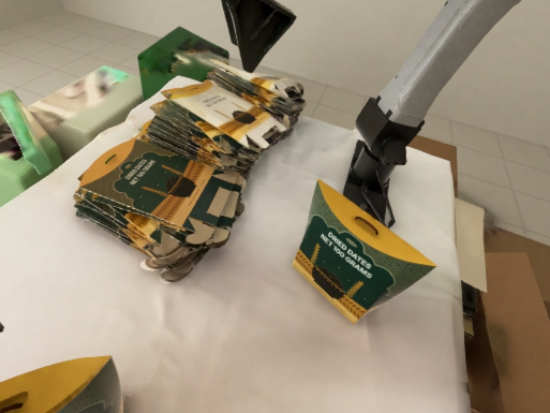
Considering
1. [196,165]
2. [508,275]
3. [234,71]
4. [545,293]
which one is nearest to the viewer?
[196,165]

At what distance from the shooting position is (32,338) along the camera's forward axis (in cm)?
33.9

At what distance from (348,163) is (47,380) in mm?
558

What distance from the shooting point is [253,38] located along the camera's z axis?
1.026 feet

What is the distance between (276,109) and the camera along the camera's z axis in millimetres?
641

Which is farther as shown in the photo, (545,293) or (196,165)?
(545,293)

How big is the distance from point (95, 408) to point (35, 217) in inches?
12.91

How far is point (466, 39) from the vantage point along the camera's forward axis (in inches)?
15.33

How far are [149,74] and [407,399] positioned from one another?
1463 millimetres

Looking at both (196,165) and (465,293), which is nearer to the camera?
(196,165)

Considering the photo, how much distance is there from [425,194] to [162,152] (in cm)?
48.2

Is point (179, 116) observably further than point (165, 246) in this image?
Yes

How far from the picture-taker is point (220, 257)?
0.45m

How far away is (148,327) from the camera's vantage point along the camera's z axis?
0.37 m

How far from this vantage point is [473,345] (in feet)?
2.86

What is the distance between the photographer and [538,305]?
931mm

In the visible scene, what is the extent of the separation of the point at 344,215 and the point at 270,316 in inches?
6.37

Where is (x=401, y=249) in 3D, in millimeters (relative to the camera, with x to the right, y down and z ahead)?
(124, 40, 336)

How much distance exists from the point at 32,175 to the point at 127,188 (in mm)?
975

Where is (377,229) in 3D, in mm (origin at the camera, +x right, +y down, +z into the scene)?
(108, 21, 354)

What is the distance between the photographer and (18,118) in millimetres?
1040

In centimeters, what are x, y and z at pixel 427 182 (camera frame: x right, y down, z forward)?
(28.8, -5.2, 63.4)

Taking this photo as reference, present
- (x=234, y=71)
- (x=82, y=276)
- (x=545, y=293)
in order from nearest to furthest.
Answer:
(x=82, y=276) → (x=234, y=71) → (x=545, y=293)
